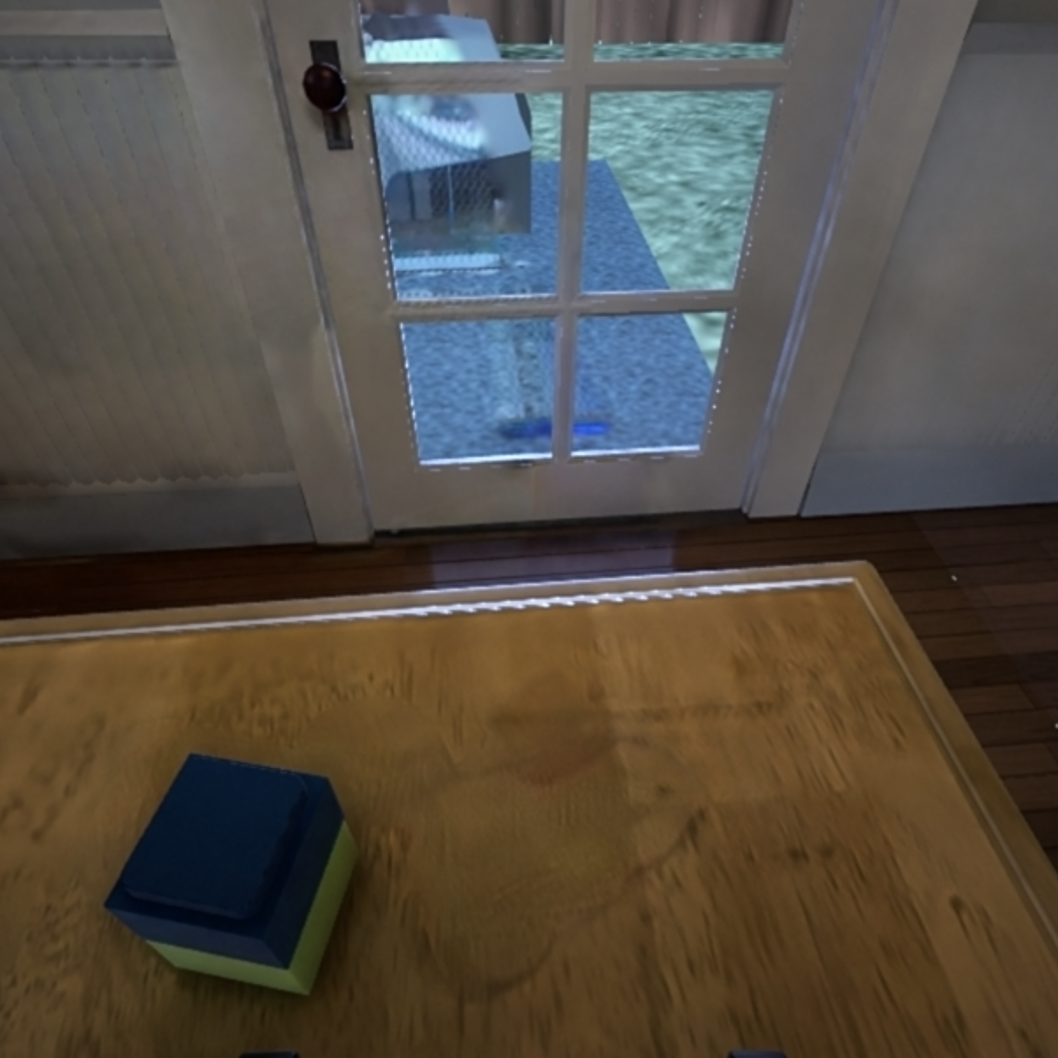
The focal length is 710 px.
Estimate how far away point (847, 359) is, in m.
1.34
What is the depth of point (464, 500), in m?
1.52
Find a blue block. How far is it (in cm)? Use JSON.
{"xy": [204, 874], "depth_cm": 13.3}
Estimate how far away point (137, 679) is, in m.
0.21
